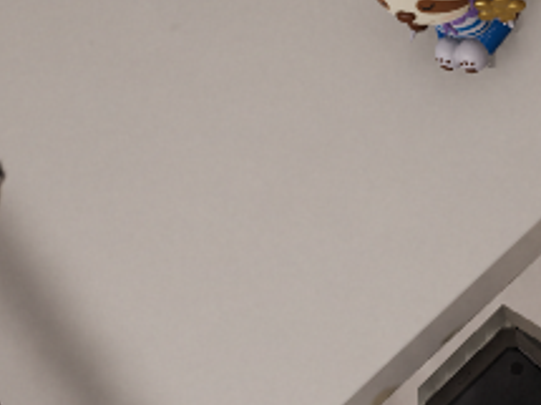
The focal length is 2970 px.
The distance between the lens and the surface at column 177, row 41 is 72cm.
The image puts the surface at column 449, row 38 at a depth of 67cm.
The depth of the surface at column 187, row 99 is 71cm.
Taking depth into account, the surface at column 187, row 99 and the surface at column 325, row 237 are 6cm apart.
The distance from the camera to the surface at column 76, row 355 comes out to 70cm.
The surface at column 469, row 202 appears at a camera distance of 66cm.
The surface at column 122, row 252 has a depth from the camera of 71cm.
